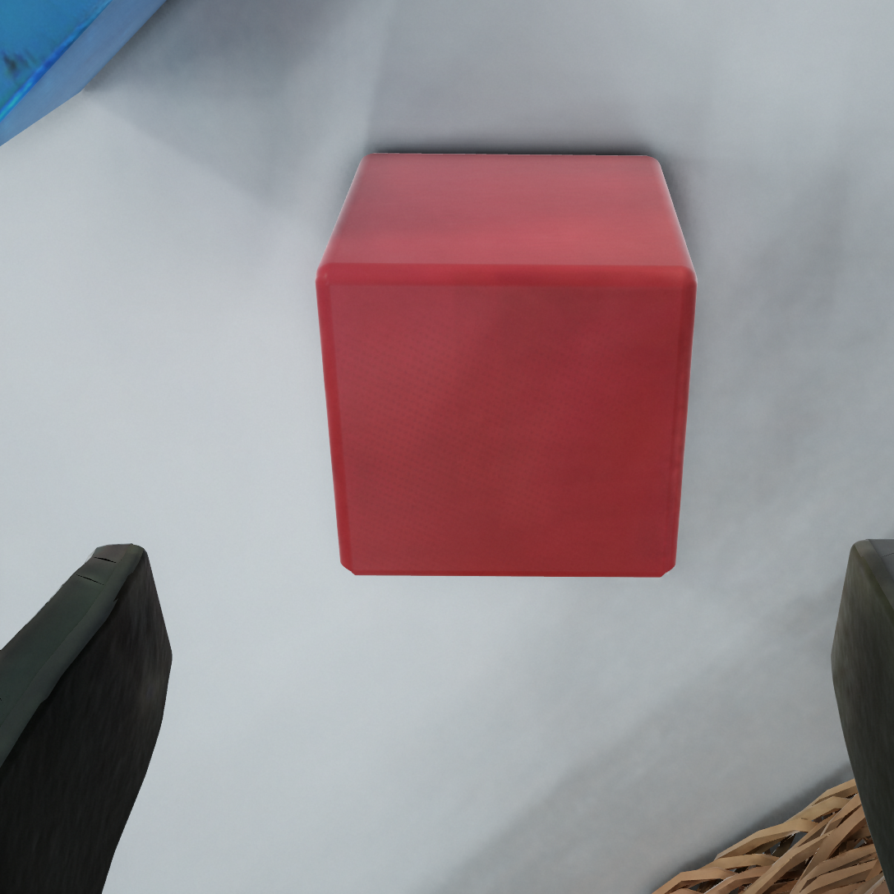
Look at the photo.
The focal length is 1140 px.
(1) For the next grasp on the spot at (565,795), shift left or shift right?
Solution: right
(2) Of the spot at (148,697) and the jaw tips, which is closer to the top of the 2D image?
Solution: the jaw tips
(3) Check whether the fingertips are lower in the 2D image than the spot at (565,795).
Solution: no
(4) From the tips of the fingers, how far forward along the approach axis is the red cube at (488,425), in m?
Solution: 0.023
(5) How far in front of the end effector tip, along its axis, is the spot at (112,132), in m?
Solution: 0.075
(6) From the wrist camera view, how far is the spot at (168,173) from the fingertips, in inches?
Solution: 3.8
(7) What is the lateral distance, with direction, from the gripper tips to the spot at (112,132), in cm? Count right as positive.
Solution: -6.5
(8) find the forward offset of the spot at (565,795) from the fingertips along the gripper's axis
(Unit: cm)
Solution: 5.9
